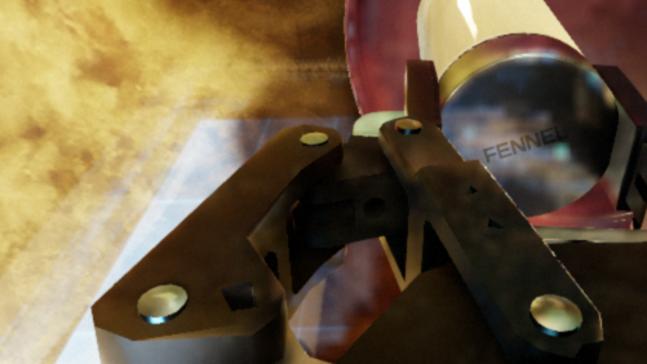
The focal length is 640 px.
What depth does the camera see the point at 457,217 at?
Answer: About 9.0 centimeters.
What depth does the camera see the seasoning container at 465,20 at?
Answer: About 16.1 centimeters.
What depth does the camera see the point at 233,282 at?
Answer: About 8.5 centimeters.
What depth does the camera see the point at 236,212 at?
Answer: About 9.9 centimeters.
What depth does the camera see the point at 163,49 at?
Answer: About 24.9 centimeters.
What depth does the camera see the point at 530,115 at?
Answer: About 13.8 centimeters.
